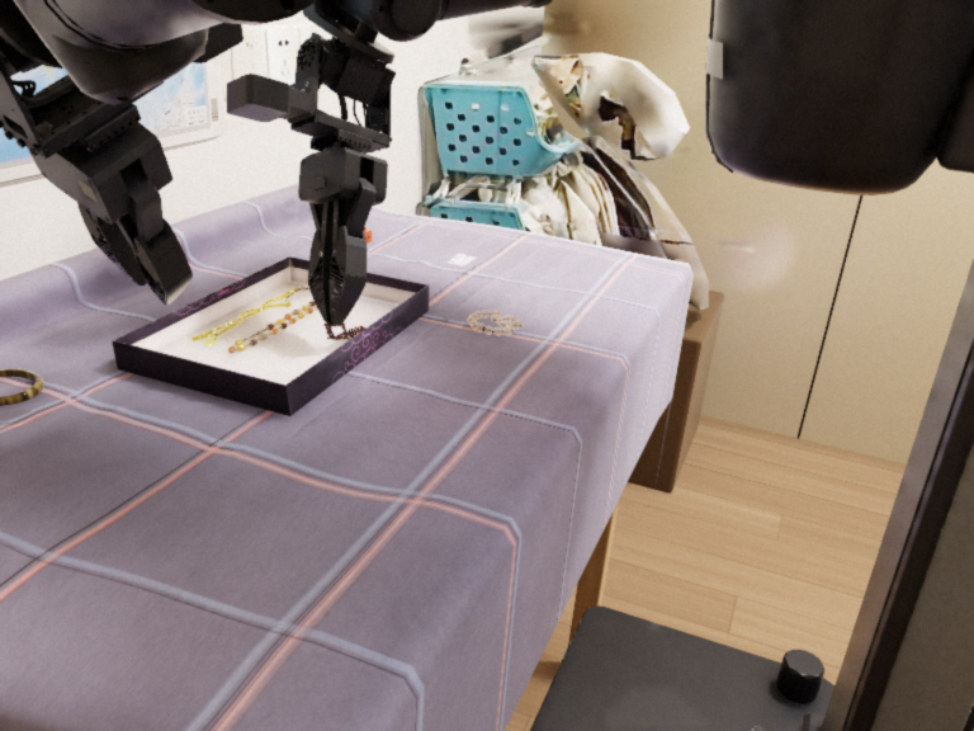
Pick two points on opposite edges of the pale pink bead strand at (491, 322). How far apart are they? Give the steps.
True size ~ 6.4 cm
Edge pixels: (467, 319), (522, 326)
Size in pixels = sqrt((522 - 467)**2 + (326 - 319)**2) = 55 px
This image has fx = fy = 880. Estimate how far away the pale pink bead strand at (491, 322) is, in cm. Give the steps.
Distance = focal length * true size / size in pixels = 880 * 6.4 / 55 = 102.4 cm
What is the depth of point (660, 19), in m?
2.216
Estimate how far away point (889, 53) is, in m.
0.555
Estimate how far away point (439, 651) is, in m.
0.546
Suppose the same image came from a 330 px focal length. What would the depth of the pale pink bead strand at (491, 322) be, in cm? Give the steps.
Distance = focal length * true size / size in pixels = 330 * 6.4 / 55 = 38.4 cm
